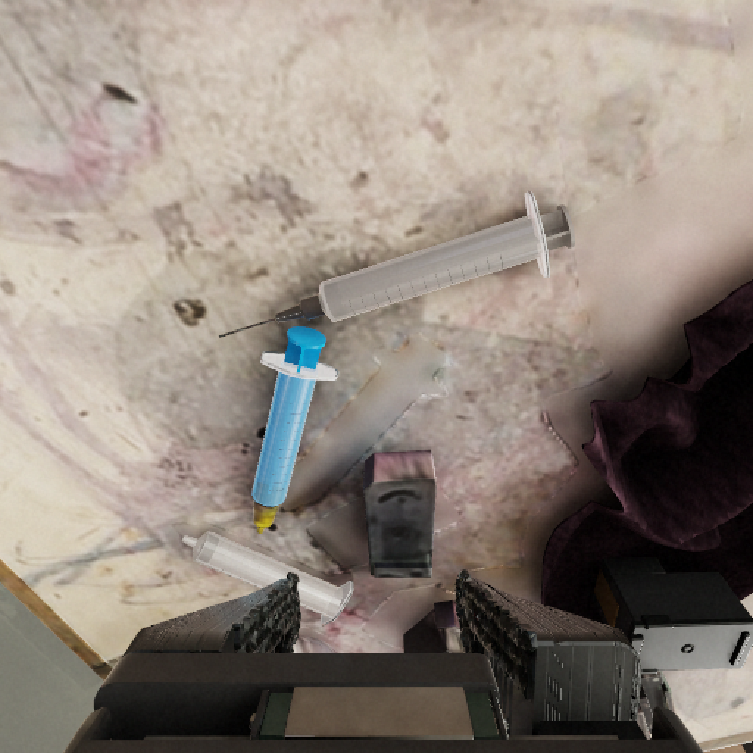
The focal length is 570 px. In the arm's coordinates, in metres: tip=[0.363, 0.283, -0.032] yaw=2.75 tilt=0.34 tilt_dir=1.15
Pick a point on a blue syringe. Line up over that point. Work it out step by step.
Blue syringe: pixel (269, 481)
Spot straight below the gripper: (379, 486)
Error right in the image ≈ -0.047 m
Error up in the image ≈ -0.002 m
Image right, in the arm's axes = (cos(yaw), sin(yaw)) = (cos(2.75), sin(2.75)) = (-0.924, 0.382)
Image up, in the arm's axes = (-sin(yaw), cos(yaw)) = (-0.382, -0.924)
Move = error right × image right + error up × image up = -0.047 × (-0.924, 0.382) + (-0.002) × (-0.382, -0.924) = (0.044, -0.016) m
New position = tip + move = (0.363, 0.283) + (0.044, -0.016) = (0.407, 0.267) m
Length of the move = √(0.044² + (-0.016)²) = 0.047 m
Already lined up (within 0.02 m)? 0.047 ≥ 0.02, so no
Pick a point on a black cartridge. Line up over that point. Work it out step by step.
Black cartridge: pixel (396, 553)
Spot straight below the gripper: (379, 486)
Error right in the image ≈ 0.007 m
Error up in the image ≈ -0.038 m
Image right, in the arm's axes = (cos(yaw), sin(yaw)) = (cos(2.75), sin(2.75)) = (-0.924, 0.382)
Image up, in the arm's axes = (-sin(yaw), cos(yaw)) = (-0.382, -0.924)
Move = error right × image right + error up × image up = 0.007 × (-0.924, 0.382) + (-0.038) × (-0.382, -0.924) = (0.008, 0.038) m
New position = tip + move = (0.363, 0.283) + (0.008, 0.038) = (0.371, 0.321) m
Length of the move = √(0.008² + 0.038²) = 0.039 m
Already lined up (within 0.02 m)? 0.039 ≥ 0.02, so no
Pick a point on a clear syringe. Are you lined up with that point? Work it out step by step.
Clear syringe: pixel (522, 243)
Spot straight below the gripper: (379, 486)
Error right in the image ≈ 0.048 m
Error up in the image ≈ 0.100 m
Image right, in the arm's axes = (cos(yaw), sin(yaw)) = (cos(2.75), sin(2.75)) = (-0.924, 0.382)
Image up, in the arm's axes = (-sin(yaw), cos(yaw)) = (-0.382, -0.924)
Move = error right × image right + error up × image up = 0.048 × (-0.924, 0.382) + 0.100 × (-0.382, -0.924) = (-0.083, -0.074) m
New position = tip + move = (0.363, 0.283) + (-0.083, -0.074) = (0.280, 0.209) m
Length of the move = √((-0.083)² + (-0.074)²) = 0.111 m
Lined up (within 0.02 m)? 0.111 ≥ 0.02, so no
